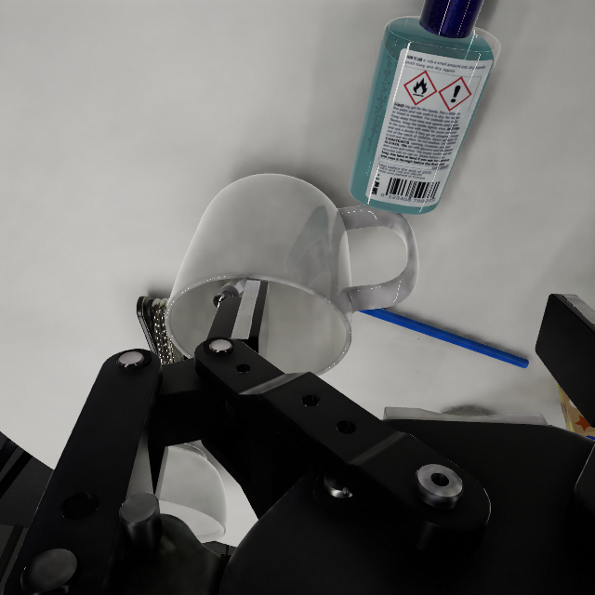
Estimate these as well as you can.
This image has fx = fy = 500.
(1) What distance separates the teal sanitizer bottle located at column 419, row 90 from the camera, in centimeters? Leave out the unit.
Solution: 21.3
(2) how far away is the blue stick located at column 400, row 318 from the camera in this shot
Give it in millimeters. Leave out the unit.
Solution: 369
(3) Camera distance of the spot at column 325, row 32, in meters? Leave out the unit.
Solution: 0.228
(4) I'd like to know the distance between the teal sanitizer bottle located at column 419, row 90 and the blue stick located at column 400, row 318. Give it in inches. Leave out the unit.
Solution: 7.4
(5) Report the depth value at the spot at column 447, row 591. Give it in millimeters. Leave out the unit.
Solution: 64
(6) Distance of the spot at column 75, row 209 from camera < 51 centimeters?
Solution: Yes
